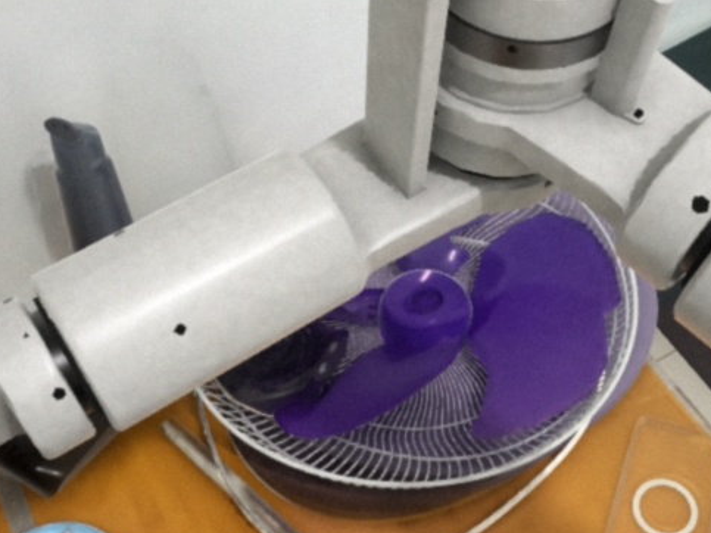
I need to know if the white guard clamp ring at [245, 510] is closer than 60 cm to the camera. Return JSON.
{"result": false}
does the white fan guard at [573, 424] exceed 40 cm in distance from the camera
Return JSON.
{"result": true}
Has the purple fan impeller at [535, 298] got more than 160 cm of space between it and the camera? Return JSON.
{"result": false}
Could you estimate how far the spot at [150, 153] is from the camera? Use cm. Return JSON.
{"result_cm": 98.5}
Give the depth of the clear phone case at [694, 471] relative to the camera. Use cm. Return JSON.
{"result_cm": 93.0}
Am I right that the spot at [140, 50] is closer to the camera than the spot at [471, 39], or not? Return JSON.
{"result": false}
